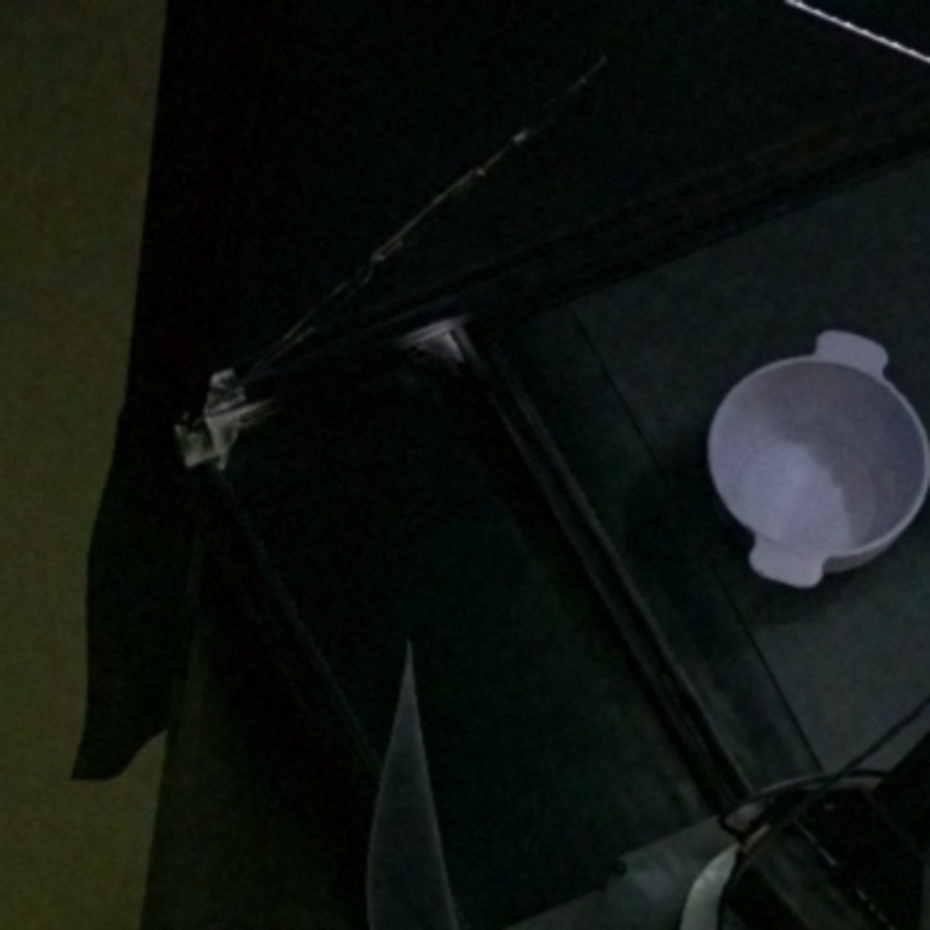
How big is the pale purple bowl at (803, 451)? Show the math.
Real size ≈ 12.2 cm
Opposite edges: (715, 512), (914, 412)
Apparent size = √((914 − 715)² + (512 − 412)²) = 223 px
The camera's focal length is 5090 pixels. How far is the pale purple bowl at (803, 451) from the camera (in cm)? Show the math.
Distance = focal length × real size / apparent size = 5090 × 12.2 / 223 = 278.5 cm
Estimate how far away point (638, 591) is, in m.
2.683
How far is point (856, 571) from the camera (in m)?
2.730
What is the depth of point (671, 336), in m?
2.771
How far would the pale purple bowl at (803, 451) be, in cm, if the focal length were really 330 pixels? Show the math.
Distance = focal length × real size / apparent size = 330 × 12.2 / 223 = 18.1 cm
